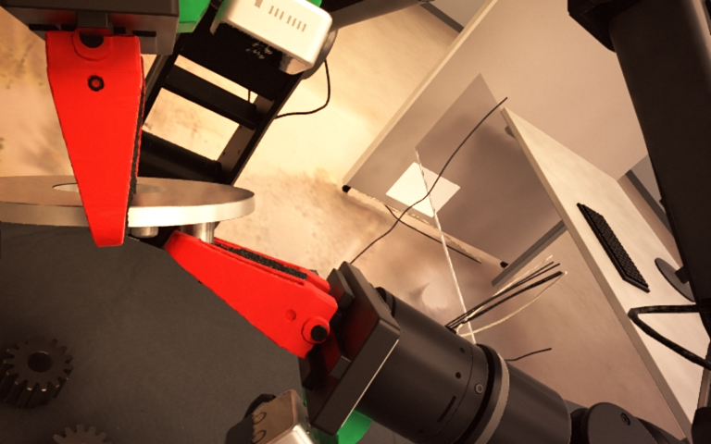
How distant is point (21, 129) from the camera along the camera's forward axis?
1819 mm

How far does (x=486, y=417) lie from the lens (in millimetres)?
257

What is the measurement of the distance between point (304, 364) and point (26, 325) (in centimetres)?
27.6

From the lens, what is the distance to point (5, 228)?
46.4cm

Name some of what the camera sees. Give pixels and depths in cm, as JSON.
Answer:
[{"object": "silver carrier plate", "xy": [143, 219], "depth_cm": 22.3}, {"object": "keyboard", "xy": [610, 238], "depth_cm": 190.3}]

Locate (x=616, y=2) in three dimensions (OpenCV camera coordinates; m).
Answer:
(0.232, -0.196, 0.512)

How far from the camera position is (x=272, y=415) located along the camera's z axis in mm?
278

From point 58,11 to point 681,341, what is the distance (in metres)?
1.87

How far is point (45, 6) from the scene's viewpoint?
17.0 centimetres

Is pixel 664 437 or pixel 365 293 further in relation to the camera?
pixel 664 437

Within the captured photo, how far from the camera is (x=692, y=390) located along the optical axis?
1.46m

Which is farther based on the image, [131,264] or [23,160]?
[23,160]

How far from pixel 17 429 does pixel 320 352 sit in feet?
0.79

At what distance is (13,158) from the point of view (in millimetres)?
1721

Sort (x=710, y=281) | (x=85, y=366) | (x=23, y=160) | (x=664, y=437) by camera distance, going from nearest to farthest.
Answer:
(x=664, y=437) → (x=85, y=366) → (x=710, y=281) → (x=23, y=160)

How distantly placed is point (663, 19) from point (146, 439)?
0.53m

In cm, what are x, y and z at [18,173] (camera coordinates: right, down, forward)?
(-99.5, -14.3, 169.4)

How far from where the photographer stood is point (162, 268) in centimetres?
53.3
